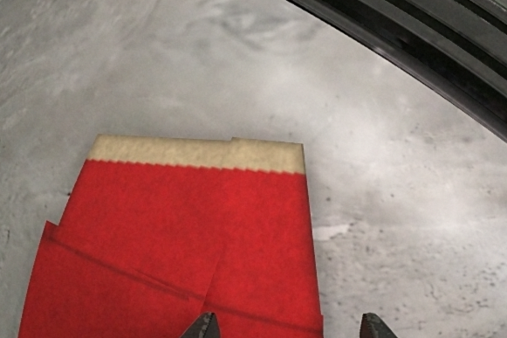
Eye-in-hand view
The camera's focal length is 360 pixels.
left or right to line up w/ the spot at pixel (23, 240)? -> Left
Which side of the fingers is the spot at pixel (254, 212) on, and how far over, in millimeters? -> Left: 14 mm
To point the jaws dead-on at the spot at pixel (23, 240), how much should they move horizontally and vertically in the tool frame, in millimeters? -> Left: 134 mm and down: 13 mm
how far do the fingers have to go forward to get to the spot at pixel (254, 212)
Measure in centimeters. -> About 4.5 cm
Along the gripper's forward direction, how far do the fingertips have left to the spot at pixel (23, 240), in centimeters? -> About 3.9 cm
